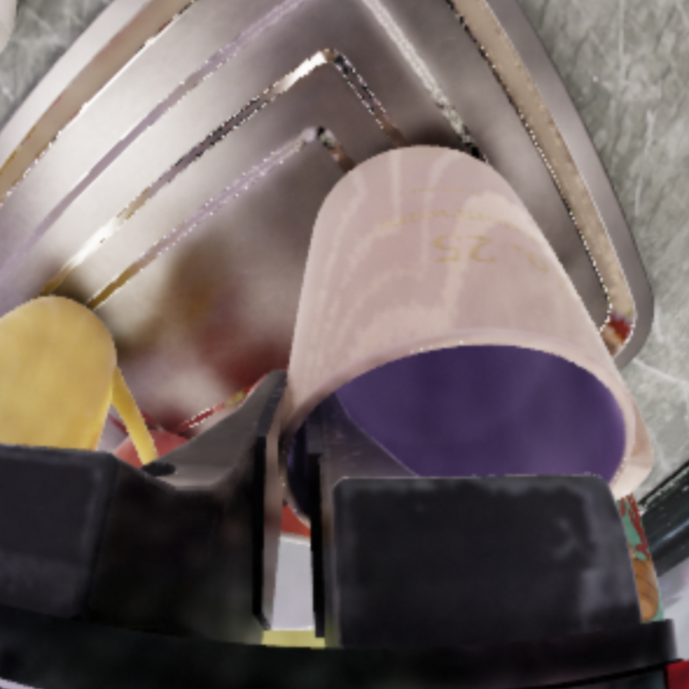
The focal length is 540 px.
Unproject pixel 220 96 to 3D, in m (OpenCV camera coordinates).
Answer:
(-0.045, -0.093, 0.182)

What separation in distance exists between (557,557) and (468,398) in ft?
0.54

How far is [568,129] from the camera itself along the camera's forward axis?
17.5cm

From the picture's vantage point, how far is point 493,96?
181mm

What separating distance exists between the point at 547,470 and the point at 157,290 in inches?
7.09

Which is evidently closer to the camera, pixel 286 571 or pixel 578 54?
pixel 578 54

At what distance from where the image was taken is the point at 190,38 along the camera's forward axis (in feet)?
0.56

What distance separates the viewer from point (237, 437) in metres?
0.09

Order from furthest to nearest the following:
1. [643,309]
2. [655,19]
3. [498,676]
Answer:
[643,309] > [655,19] > [498,676]

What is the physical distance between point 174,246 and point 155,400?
0.10 m

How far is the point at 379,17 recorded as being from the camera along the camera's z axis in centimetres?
16.4

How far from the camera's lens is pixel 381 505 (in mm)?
34

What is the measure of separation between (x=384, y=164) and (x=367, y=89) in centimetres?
3.5

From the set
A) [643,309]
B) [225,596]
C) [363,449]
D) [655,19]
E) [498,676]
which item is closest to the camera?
[498,676]

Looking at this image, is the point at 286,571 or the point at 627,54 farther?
the point at 286,571

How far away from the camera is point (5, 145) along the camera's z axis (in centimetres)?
18.0

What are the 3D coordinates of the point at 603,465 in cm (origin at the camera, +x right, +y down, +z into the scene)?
(6.8, 3.1, 12.6)

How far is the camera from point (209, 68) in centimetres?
17.6

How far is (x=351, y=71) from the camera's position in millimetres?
176

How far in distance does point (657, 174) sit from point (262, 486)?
0.672 feet

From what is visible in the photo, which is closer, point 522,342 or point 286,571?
point 522,342

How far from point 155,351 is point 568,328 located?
20.8cm

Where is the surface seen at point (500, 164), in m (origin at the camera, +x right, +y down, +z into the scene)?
(0.062, -0.070, 0.197)
